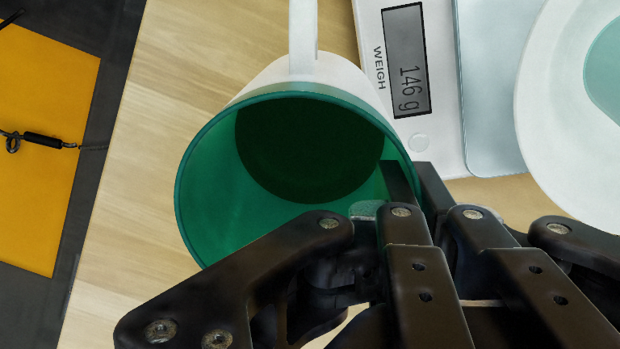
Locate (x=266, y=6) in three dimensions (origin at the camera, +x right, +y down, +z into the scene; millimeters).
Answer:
(-25, -96, 280)

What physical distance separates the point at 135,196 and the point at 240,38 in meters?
0.131

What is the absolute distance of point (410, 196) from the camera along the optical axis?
0.136m

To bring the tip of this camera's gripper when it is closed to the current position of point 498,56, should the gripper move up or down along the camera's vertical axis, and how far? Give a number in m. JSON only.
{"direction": "up", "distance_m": 0.067}

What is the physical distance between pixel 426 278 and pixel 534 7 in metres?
0.215

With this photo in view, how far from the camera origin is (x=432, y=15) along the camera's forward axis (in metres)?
0.261

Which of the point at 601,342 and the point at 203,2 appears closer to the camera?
the point at 601,342

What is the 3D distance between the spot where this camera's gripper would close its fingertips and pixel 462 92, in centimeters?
12.5

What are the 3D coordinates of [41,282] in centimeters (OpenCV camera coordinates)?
(-69.5, 27.9, 126.2)

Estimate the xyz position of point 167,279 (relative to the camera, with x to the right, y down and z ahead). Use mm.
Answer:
(-105, 77, 359)

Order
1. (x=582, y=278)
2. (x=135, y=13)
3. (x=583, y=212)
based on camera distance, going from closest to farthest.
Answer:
(x=582, y=278)
(x=583, y=212)
(x=135, y=13)

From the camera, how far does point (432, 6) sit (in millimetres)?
259

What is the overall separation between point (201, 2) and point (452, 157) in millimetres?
173

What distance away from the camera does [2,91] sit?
106.3 centimetres

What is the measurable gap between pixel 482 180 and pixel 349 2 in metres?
0.141

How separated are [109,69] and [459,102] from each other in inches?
36.68

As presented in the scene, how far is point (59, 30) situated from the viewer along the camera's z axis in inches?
39.59

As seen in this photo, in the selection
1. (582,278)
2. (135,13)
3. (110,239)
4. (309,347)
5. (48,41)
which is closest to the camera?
(582,278)

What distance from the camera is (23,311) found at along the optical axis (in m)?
1.303

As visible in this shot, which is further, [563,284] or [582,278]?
[582,278]

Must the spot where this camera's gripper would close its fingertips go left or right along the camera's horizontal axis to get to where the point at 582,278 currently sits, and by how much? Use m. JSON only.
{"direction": "right", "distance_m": 0.035}

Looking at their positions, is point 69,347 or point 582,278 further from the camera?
point 69,347

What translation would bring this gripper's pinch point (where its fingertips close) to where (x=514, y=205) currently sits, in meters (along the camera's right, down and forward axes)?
(0.104, 0.016, 0.155)

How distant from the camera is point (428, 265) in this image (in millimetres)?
90

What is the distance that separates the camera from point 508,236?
11.0 cm

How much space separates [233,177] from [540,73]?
0.475 ft

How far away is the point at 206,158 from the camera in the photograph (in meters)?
0.172
